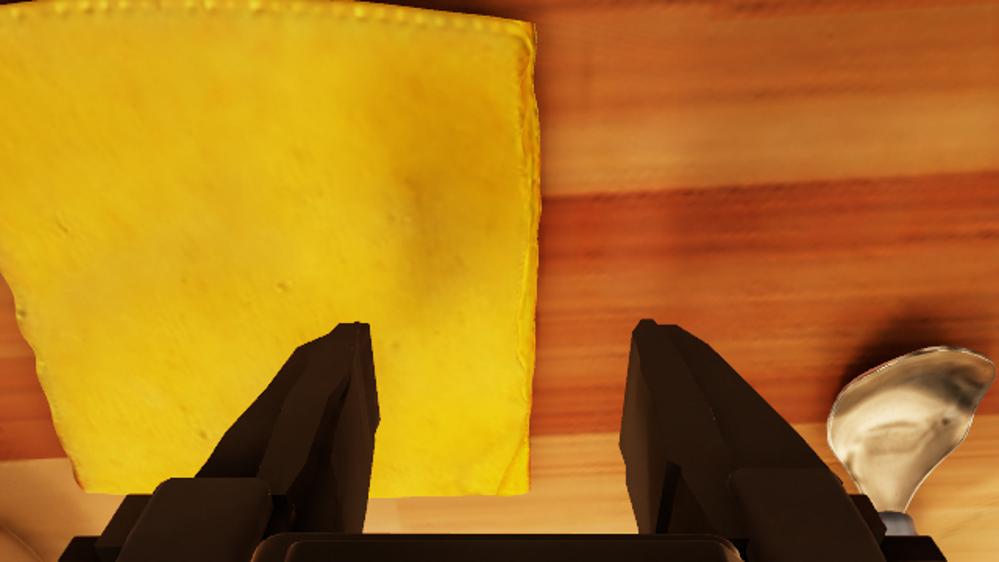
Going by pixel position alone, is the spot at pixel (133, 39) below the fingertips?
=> no
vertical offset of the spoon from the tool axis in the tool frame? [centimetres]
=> 2.8 down
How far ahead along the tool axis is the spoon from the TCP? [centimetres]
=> 2.4
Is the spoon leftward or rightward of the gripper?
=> right
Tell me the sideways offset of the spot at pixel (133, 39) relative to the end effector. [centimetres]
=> 5.7 left
